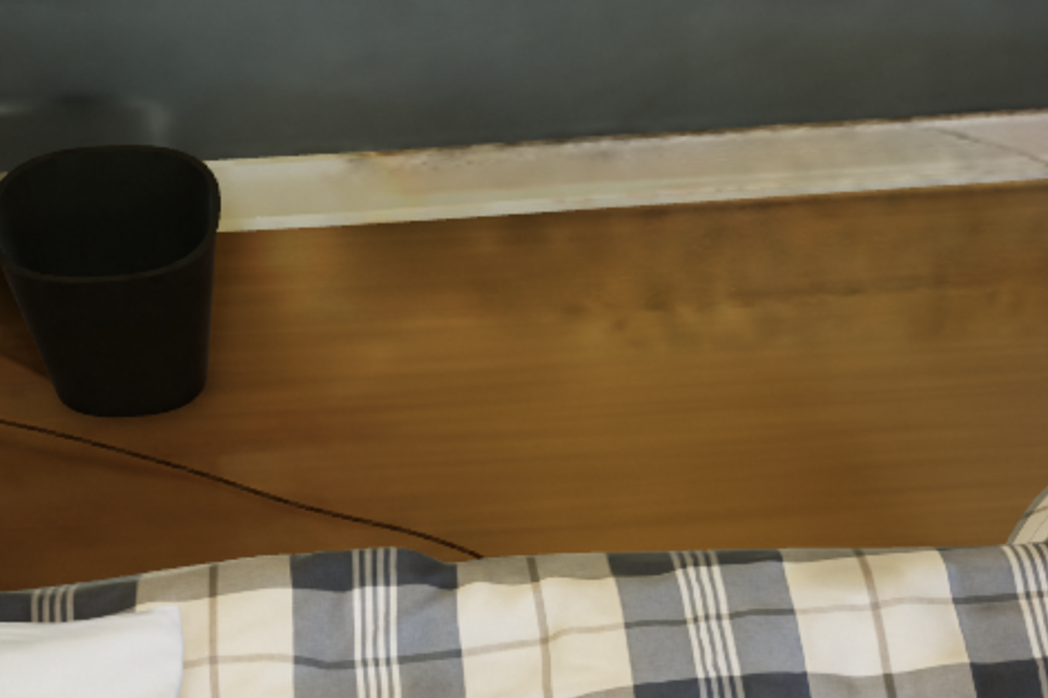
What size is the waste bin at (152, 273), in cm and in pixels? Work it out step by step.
Real size ≈ 32.7 cm
Opposite edges: (103, 145), (103, 417)
Size in pixels = 417 - 145 = 272 px
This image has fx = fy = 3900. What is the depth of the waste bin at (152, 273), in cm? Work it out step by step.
Depth = focal length * real size / size in pixels = 3900 * 32.7 / 272 = 468.9 cm
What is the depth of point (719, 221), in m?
4.836
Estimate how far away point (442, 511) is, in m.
4.558
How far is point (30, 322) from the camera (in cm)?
455.4
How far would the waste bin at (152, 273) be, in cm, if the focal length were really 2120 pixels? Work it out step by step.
Depth = focal length * real size / size in pixels = 2120 * 32.7 / 272 = 254.9 cm
